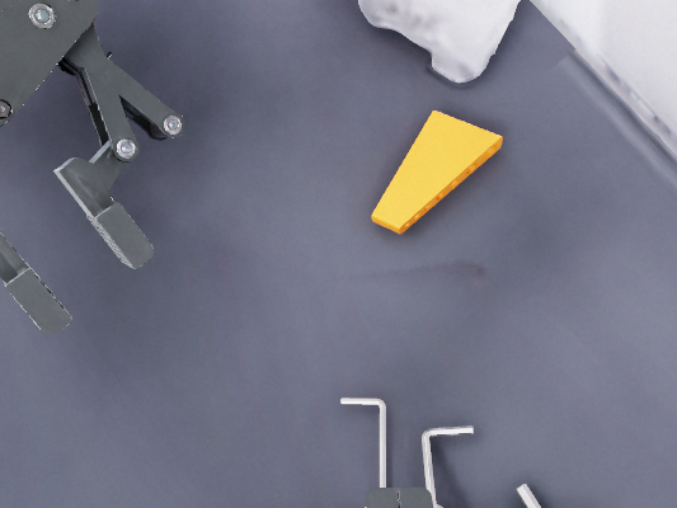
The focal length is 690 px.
<question>Find the distance between the hex key holder located at <428, 163> and the camera. (Unit: cm) Digits only.</question>
<answer>29.3</answer>
<question>Find which of point <259, 440> and point <308, 22> lies farther from the camera.</question>
<answer>point <308, 22></answer>
<question>What is the depth value of point <62, 479> in cm? Digits only.</question>
<answer>26.6</answer>
<question>Going by depth from the camera, is point <649, 410> the nearer one relative to point <65, 255>?</question>
<answer>Yes.</answer>
<question>How far from the camera would you say point <414, 216> is in cm? Digits only.</question>
<answer>28.8</answer>
<question>Checking: how far is point <41, 440> from my camera right now in cm? Digits only.</question>
<answer>27.3</answer>
